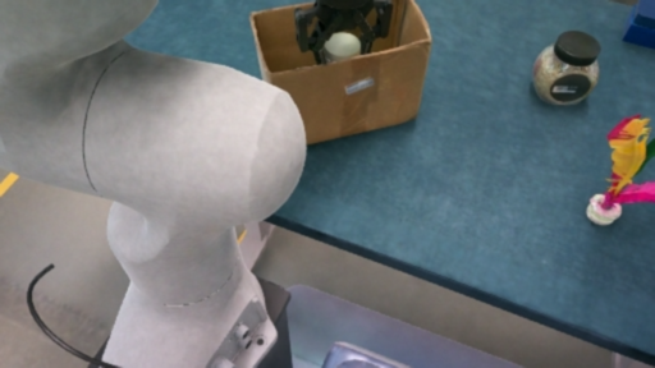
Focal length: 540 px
Looking through the camera, point (393, 30) is about 33.8 in away.
Looking through the camera, point (471, 279) is about 27.5 in away.
Looking through the camera, point (477, 49) is about 38.1 in away.
Looking through the camera, the colourful feather shuttlecock at (623, 155) is about 26.0 in away.
